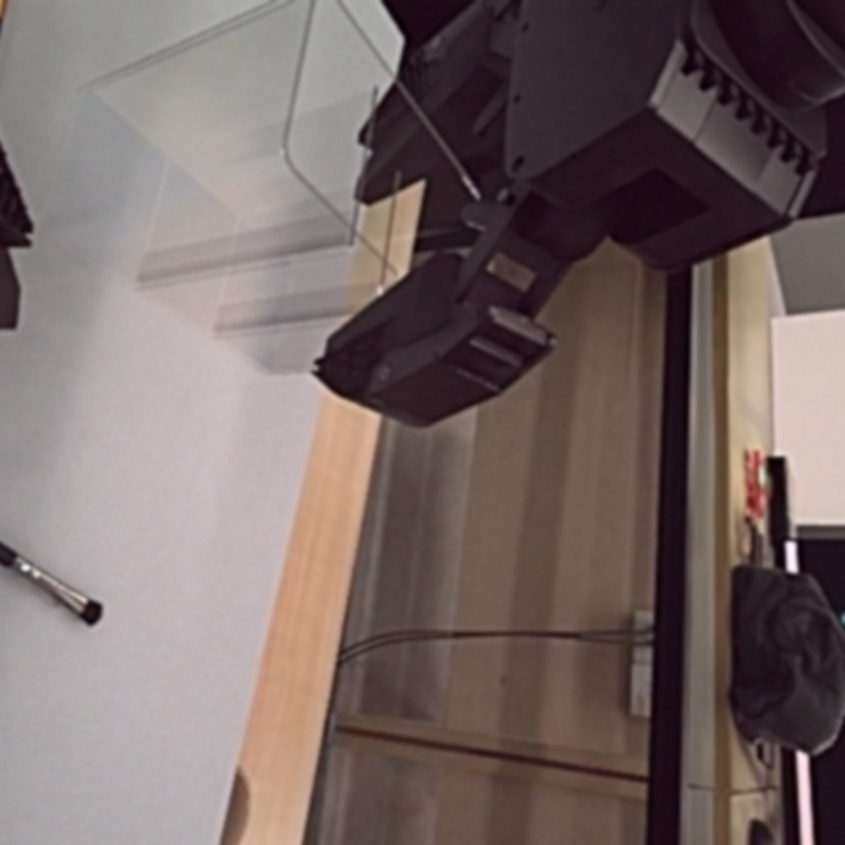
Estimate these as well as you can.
**Give the two-axis move, ignoring depth, that centers the gripper on the spot at (x=536, y=212). In cm, please.**
Right 12 centimeters; up 8 centimeters.

**how much sideways and how much vertical for the gripper to target the spot at (x=324, y=671)
In cm, please.**
Right 2 centimeters; down 8 centimeters.

**What's the remaining forward stroke to the spot at (x=252, y=745) (cm)?**
30 centimeters.

**What distance is the spot at (x=536, y=212) from the camera at (cm)?**
21 centimeters.

**Homework: given the wrist camera view, must the robot's hand move up or down to point directly at the spot at (x=252, y=745)?**
Down.

